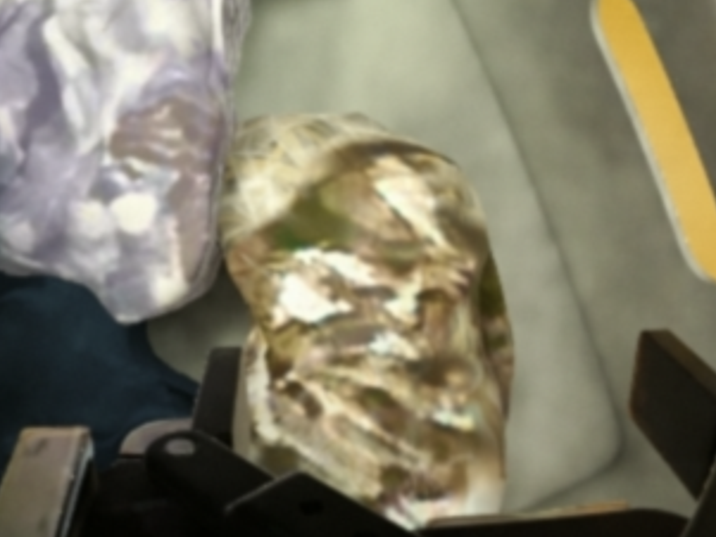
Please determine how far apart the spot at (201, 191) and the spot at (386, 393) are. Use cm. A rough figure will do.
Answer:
It comes to 8 cm.
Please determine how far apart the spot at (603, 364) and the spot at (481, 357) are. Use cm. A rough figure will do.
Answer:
It comes to 11 cm.
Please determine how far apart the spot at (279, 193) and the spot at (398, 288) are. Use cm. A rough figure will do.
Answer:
It comes to 5 cm.
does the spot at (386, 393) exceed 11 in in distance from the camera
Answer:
no
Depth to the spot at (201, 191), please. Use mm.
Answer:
210 mm, roughly.
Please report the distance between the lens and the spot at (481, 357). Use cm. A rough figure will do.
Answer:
The camera is 25 cm from the spot at (481, 357).
